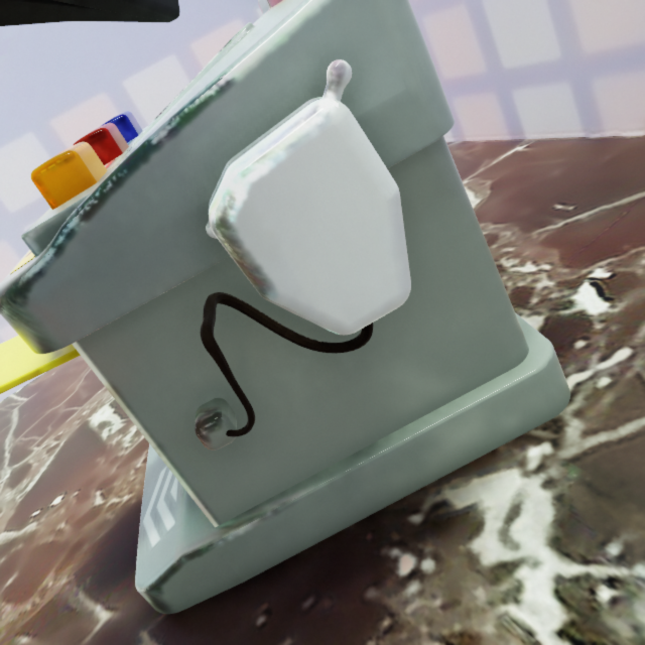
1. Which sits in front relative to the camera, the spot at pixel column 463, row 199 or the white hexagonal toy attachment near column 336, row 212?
the white hexagonal toy attachment near column 336, row 212
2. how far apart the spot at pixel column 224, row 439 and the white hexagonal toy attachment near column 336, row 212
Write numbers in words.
eighty-six millimetres
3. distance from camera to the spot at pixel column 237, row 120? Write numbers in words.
one hundred seventy-six millimetres
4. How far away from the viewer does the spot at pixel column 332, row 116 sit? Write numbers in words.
one hundred forty-nine millimetres
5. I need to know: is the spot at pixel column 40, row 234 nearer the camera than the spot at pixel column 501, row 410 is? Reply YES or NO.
YES
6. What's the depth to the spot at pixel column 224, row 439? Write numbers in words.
two hundred two millimetres
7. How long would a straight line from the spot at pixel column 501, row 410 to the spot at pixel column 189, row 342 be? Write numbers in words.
one hundred eleven millimetres
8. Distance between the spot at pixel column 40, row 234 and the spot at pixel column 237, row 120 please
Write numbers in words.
sixty-eight millimetres
